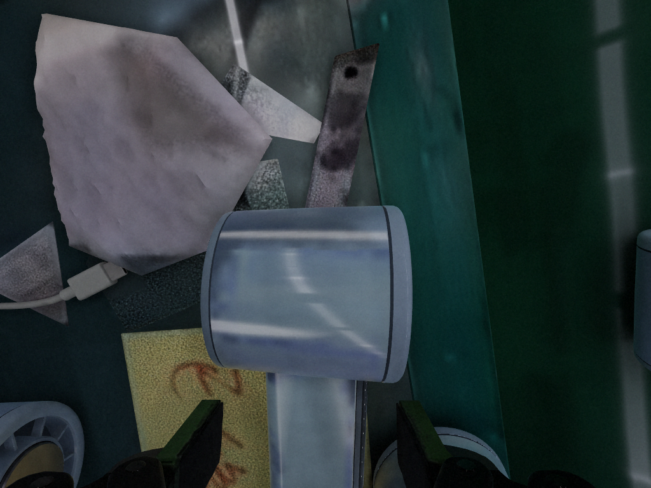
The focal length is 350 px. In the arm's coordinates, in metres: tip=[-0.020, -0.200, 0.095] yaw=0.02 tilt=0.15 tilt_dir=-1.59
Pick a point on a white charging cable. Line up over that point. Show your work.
White charging cable: pixel (31, 304)
Going straight down, the gripper lands at: (312, 398)
Error right in the image ≈ -0.122 m
Error up in the image ≈ 0.040 m
Image right, in the arm's axes = (cos(yaw), sin(yaw)) = (cos(0.02), sin(0.02)) = (1.000, 0.020)
Image up, in the arm's axes = (-sin(yaw), cos(yaw)) = (-0.020, 1.000)
Move = error right × image right + error up × image up = -0.122 × (1.000, 0.020) + 0.040 × (-0.020, 1.000) = (-0.123, 0.038) m
Goal = tip + move = (-0.020, -0.200) + (-0.123, 0.038) = (-0.143, -0.162) m
Length of the move = √((-0.123)² + 0.038²) = 0.129 m
Already lined up (within 0.02 m)? 0.129 ≥ 0.02, so no
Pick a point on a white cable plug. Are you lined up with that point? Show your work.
White cable plug: pixel (89, 277)
Going straight down, the gripper lands at: (312, 398)
Error right in the image ≈ -0.094 m
Error up in the image ≈ 0.053 m
Image right, in the arm's axes = (cos(yaw), sin(yaw)) = (cos(0.02), sin(0.02)) = (1.000, 0.020)
Image up, in the arm's axes = (-sin(yaw), cos(yaw)) = (-0.020, 1.000)
Move = error right × image right + error up × image up = -0.094 × (1.000, 0.020) + 0.053 × (-0.020, 1.000) = (-0.095, 0.051) m
Goal = tip + move = (-0.020, -0.200) + (-0.095, 0.051) = (-0.115, -0.149) m
Length of the move = √((-0.095)² + 0.051²) = 0.108 m
Lined up (within 0.02 m)? 0.108 ≥ 0.02, so no
